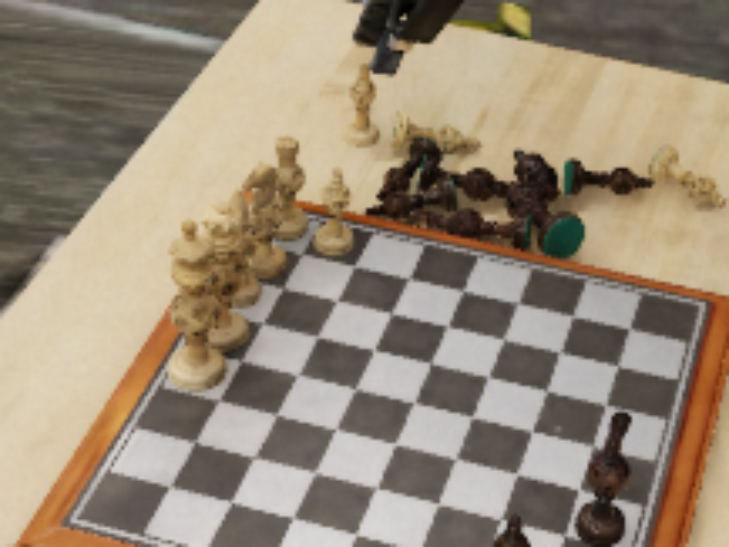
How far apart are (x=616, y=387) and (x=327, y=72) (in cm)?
44.7

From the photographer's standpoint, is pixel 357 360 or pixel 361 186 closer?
pixel 357 360

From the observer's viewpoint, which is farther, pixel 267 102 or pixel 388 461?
pixel 267 102

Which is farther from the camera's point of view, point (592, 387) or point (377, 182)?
point (377, 182)

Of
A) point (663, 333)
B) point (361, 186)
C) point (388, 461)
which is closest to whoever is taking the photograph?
point (388, 461)

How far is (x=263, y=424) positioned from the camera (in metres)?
1.168

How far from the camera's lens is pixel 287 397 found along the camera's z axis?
1188 mm

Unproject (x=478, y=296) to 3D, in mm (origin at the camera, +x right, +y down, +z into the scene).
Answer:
(80, 16, 1272)

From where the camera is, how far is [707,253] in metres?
1.350

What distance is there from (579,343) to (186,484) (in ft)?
0.947

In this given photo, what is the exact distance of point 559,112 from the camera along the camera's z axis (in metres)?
1.489

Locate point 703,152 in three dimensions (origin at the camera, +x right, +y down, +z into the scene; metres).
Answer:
(0.271, -0.097, 1.451)

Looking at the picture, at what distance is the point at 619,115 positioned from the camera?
58.58 inches

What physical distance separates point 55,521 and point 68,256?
27.5cm

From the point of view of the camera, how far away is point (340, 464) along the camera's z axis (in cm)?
114.3

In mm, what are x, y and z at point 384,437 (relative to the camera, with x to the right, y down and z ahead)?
(13, 104, 1162)

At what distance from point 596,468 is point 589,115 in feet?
1.590

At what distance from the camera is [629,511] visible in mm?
1119

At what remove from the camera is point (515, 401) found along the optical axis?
119.2cm

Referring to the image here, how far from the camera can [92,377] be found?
122.6cm

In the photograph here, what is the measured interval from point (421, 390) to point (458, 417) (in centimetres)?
3.4

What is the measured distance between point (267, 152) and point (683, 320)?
1.199 feet

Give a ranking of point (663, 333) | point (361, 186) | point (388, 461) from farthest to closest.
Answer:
point (361, 186) > point (663, 333) > point (388, 461)
